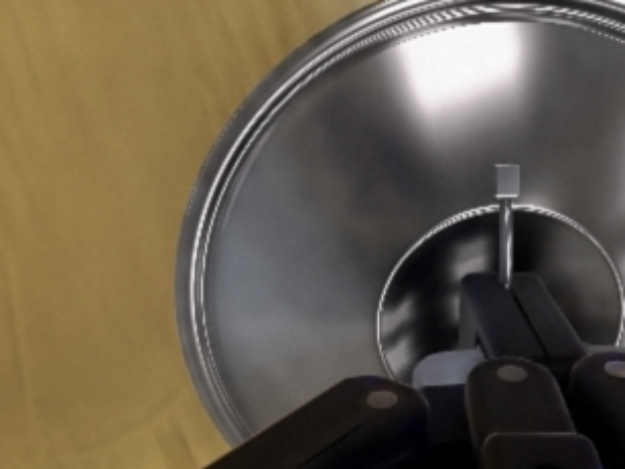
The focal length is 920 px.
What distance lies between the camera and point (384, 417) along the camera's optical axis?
11.4 centimetres

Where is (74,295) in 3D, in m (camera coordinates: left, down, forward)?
(0.067, 0.017, 0.255)

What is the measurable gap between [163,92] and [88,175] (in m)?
0.03

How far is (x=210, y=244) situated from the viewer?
0.566 feet

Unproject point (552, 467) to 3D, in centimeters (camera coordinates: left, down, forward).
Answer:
(-2.5, 2.4, 9.5)

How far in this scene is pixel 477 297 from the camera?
0.15 metres

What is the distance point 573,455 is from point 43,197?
182 mm

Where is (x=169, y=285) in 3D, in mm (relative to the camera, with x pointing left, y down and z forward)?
(40, 14, 254)

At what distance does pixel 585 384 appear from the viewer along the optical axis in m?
0.12

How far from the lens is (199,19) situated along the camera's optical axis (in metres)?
0.23

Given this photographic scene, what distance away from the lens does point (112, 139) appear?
240 mm

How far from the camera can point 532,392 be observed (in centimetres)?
11.9

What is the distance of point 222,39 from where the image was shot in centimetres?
23.2

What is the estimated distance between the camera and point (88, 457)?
0.892 ft
